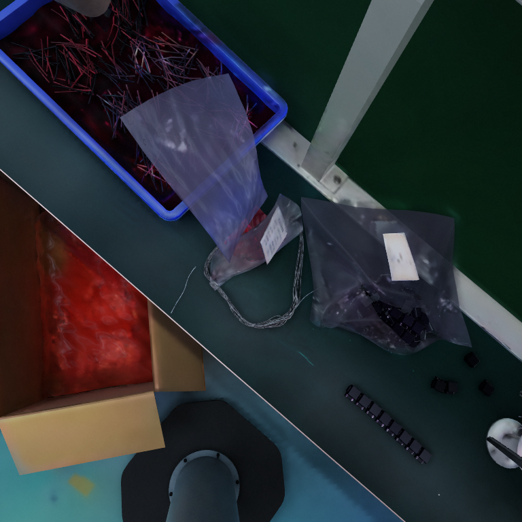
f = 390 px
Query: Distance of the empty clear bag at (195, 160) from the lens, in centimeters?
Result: Around 50.9 cm.
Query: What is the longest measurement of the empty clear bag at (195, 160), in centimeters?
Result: It comes to about 20.4 cm.
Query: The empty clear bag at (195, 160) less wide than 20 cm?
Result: yes
